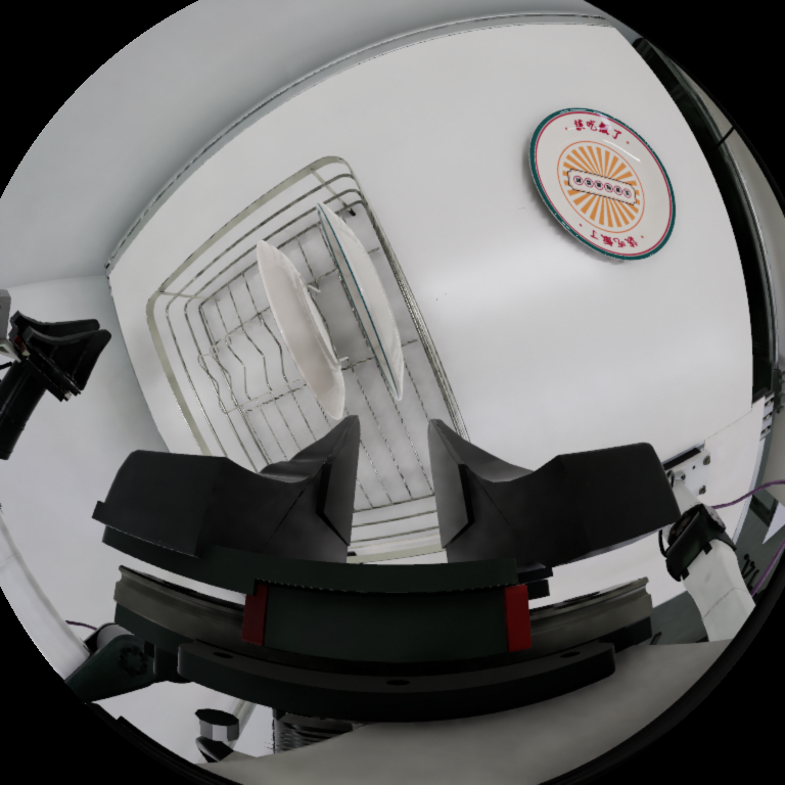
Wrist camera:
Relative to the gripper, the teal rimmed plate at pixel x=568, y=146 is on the right.
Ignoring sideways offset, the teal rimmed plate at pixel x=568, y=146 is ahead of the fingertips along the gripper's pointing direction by 29 centimeters.
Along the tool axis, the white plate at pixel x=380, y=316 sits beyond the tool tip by 6 centimeters.
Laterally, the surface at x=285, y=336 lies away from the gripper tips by 7 centimeters left.
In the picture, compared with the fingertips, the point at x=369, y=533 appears lower.
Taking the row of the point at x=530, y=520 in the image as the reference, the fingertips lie above it.
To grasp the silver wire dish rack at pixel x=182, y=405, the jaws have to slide left.
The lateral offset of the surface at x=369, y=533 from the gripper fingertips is 4 centimeters left.
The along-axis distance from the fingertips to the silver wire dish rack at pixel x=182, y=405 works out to 10 centimeters.
